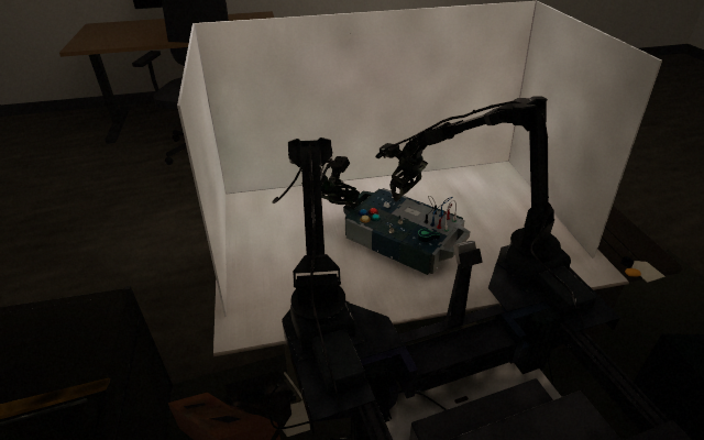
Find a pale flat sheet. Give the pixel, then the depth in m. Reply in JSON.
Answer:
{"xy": [651, 272], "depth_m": 1.395}

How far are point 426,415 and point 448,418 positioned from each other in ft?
0.310

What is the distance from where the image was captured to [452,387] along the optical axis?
1146 mm

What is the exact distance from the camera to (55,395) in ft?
4.078

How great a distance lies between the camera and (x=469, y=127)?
46.39 inches

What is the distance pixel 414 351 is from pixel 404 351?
45mm

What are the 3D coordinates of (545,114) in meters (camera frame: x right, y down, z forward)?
(0.437, -0.238, 1.059)

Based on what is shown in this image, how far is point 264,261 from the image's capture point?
146.2 centimetres

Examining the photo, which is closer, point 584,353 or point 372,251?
point 584,353

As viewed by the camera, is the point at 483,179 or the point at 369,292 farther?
the point at 483,179

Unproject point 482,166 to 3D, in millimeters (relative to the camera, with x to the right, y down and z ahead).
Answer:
(528, -216, 1894)

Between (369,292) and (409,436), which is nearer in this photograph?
(409,436)

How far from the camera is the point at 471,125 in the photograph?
1.172 meters

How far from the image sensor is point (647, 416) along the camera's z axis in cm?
90.8

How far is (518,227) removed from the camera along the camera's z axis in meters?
1.578

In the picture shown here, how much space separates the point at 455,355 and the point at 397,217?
1.775 feet

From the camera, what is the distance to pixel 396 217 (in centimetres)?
148.7

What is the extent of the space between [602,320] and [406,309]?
18.86 inches
